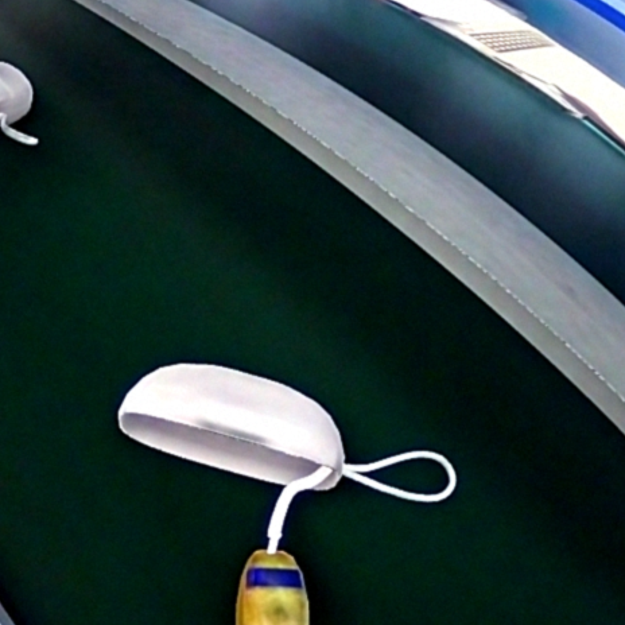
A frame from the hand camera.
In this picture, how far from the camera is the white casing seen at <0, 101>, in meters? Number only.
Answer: 0.285
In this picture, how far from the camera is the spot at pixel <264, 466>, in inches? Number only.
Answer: 8.2
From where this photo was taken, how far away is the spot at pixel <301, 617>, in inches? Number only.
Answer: 5.7
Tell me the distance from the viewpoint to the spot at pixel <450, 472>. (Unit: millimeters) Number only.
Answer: 223
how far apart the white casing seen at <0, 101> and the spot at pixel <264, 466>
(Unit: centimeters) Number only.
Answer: 30.6
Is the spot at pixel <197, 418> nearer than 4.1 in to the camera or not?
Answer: nope
